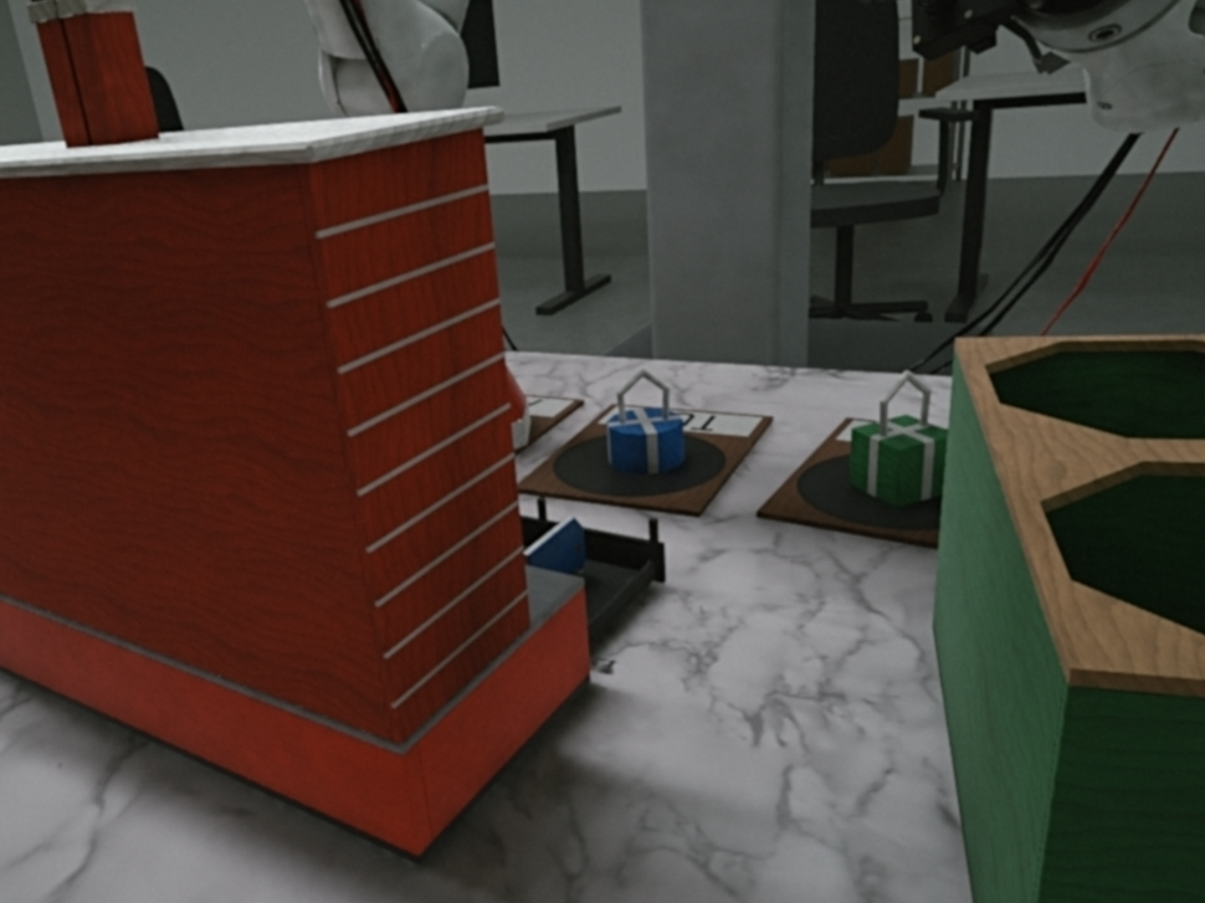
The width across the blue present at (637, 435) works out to 4.6 centimeters.
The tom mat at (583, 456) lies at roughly 63.9 centimeters from the camera.
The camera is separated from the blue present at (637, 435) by 59.4 centimeters.
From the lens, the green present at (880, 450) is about 52.7 centimeters away.
